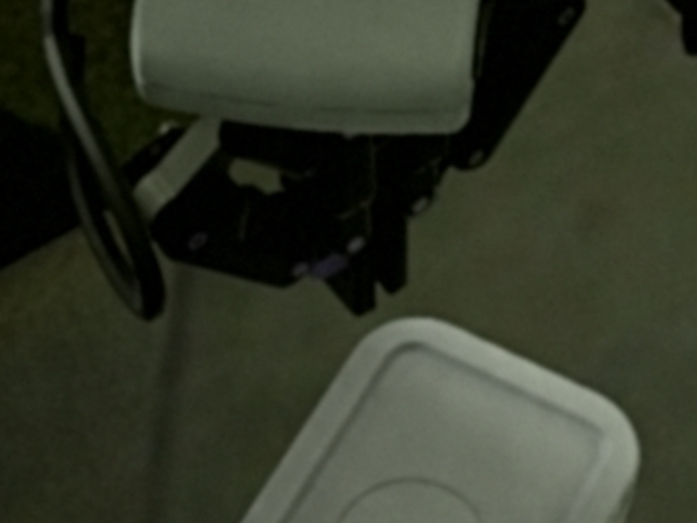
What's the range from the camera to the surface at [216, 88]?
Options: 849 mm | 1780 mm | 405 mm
405 mm
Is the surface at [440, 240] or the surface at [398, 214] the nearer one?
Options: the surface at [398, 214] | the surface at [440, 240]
the surface at [398, 214]
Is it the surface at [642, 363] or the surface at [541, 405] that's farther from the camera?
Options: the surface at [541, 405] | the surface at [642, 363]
the surface at [642, 363]
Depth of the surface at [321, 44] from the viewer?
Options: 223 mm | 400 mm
400 mm
